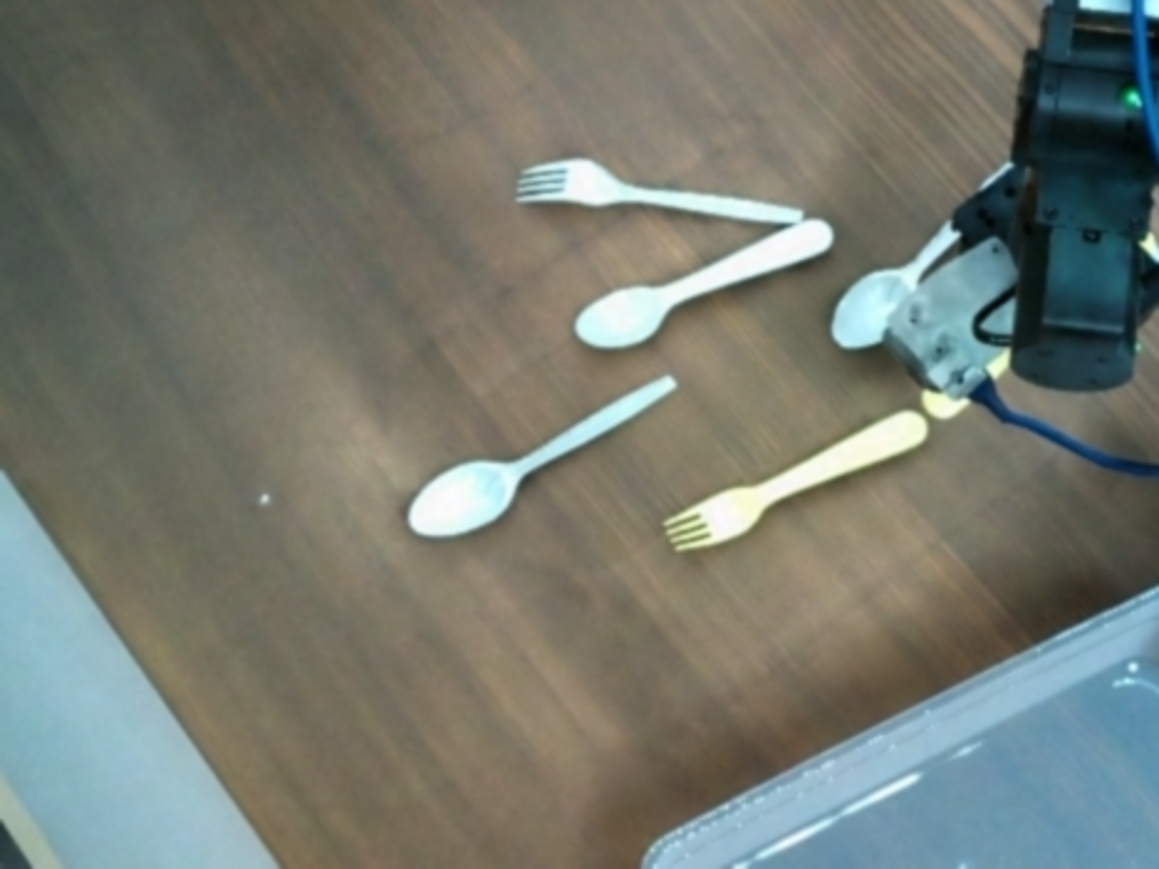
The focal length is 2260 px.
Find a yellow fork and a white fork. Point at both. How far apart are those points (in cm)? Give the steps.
Yellow fork: at (744, 506), depth ≈ 123.7 cm
White fork: at (600, 186), depth ≈ 130.8 cm
Gap in the image plane ≈ 20.0 cm
Depth gap = 130.8 - 123.7 = 7.1 cm
Distance = √(gap in the image plane² + depth gap²) = √(20.0² + 7.1²) = 21.2 cm
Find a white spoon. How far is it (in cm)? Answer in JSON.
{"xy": [456, 488], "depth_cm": 123.9}
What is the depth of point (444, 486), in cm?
123.5
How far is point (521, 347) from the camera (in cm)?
127.8
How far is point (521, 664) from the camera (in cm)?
120.5
